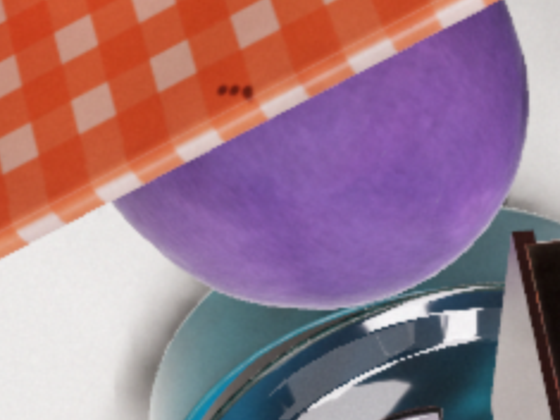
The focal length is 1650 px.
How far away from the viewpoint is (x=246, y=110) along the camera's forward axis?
18.0cm

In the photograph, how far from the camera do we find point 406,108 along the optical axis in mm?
229

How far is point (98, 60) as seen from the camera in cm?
19.1

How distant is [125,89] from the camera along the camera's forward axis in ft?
0.615

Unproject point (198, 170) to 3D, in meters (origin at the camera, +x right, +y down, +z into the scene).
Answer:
(-0.011, -0.006, 0.234)

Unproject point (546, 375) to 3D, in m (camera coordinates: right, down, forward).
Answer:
(0.021, 0.013, 0.130)

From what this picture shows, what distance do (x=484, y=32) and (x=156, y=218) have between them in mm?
56

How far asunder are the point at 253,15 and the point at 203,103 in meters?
0.012

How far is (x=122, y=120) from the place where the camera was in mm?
186

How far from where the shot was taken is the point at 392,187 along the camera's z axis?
234 millimetres

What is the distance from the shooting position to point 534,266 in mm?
140

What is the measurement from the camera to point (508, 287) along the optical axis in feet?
0.480

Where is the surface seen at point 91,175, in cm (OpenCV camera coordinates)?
(-2.1, -0.4, 18.4)

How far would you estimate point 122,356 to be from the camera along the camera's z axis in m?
0.341
